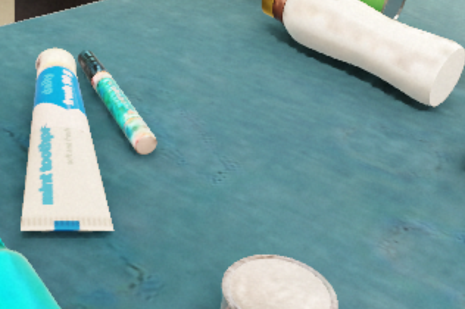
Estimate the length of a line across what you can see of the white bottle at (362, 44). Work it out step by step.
Actual span ~ 5.4 cm
Edge pixels: (353, 64), (379, 12)
Apparent span = sqrt((379 - 353)**2 + (64 - 12)**2) = 58 px
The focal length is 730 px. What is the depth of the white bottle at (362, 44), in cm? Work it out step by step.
Depth = focal length * actual span / apparent span = 730 * 5.4 / 58 = 68.0 cm
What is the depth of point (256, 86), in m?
0.654
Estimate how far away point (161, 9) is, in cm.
76.7
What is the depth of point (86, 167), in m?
0.469
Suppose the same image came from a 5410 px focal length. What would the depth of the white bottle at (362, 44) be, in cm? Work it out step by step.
Depth = focal length * actual span / apparent span = 5410 * 5.4 / 58 = 503.7 cm
